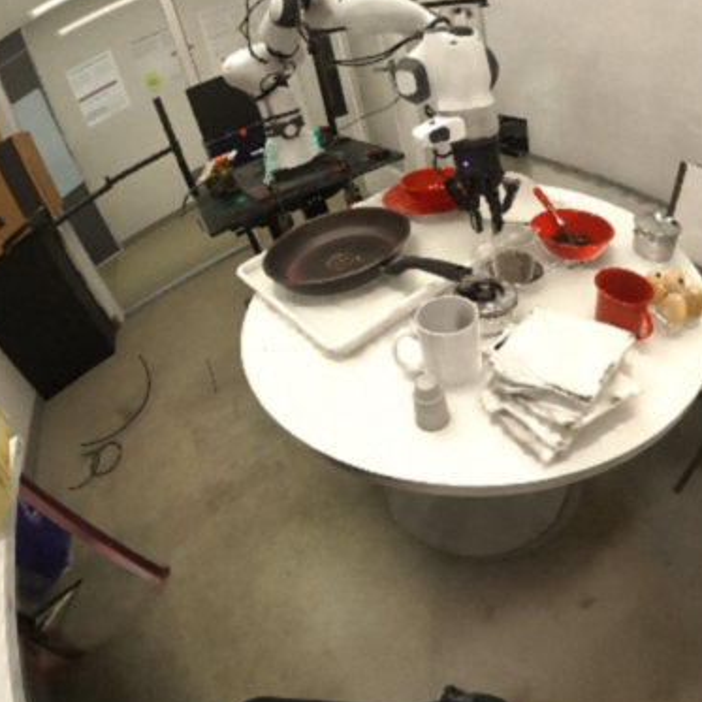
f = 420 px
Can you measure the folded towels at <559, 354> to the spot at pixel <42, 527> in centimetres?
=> around 178.2 cm
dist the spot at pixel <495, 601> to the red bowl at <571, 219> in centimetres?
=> around 94.0 cm
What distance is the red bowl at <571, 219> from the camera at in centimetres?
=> around 75.3 cm
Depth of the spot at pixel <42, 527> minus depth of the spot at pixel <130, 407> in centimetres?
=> around -69.4 cm
